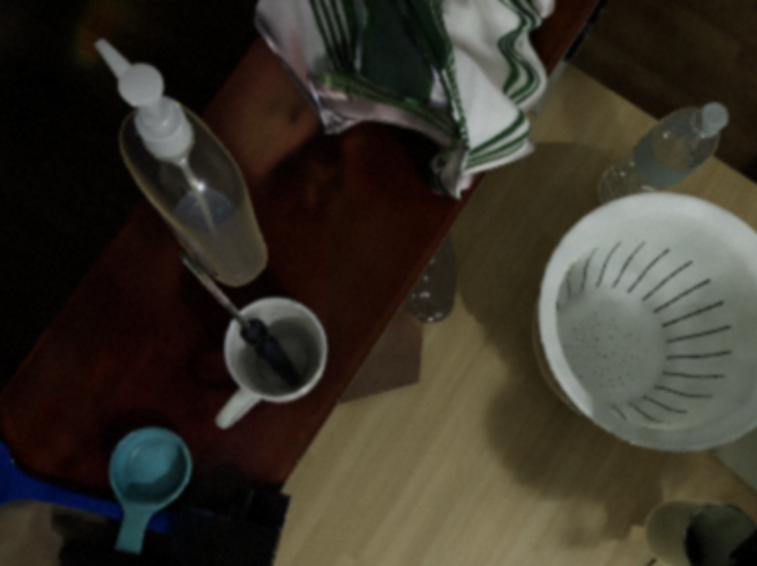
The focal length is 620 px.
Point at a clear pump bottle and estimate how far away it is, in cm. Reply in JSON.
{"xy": [205, 169], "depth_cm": 39.9}
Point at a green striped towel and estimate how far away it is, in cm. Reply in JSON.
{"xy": [411, 36], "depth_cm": 45.5}
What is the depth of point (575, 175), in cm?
79.2
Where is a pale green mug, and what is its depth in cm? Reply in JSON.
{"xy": [720, 523], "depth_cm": 66.6}
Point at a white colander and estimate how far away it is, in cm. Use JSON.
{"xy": [590, 333], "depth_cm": 76.3}
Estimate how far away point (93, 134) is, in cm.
169.7
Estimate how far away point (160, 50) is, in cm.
173.0
